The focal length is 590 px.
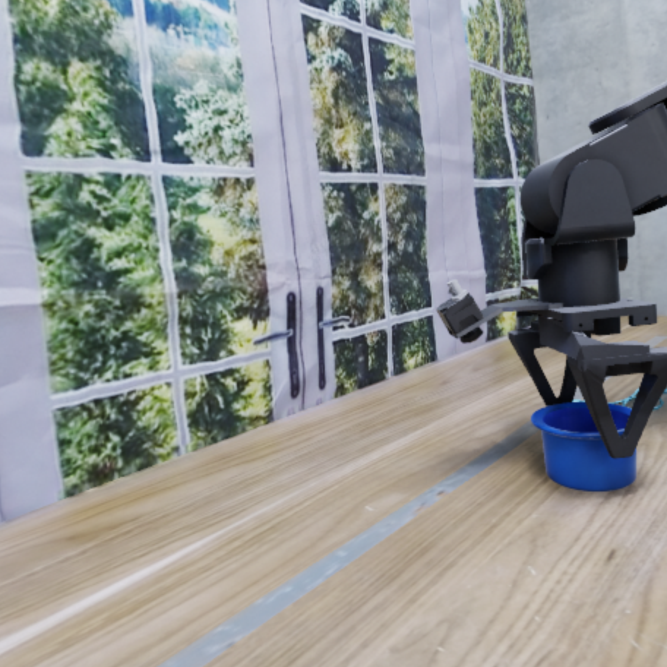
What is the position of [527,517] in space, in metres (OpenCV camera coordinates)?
(0.133, 0.122, 0.403)

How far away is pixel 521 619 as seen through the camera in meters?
0.302

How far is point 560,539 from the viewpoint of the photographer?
1.218 feet

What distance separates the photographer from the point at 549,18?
116.4cm

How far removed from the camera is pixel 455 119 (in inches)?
37.11

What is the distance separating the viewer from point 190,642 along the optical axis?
31.7 cm

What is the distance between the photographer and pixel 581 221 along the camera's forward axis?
15.28 inches

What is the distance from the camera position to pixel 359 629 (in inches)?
12.22

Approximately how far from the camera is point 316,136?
0.714 m

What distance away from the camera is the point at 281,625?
0.322 meters
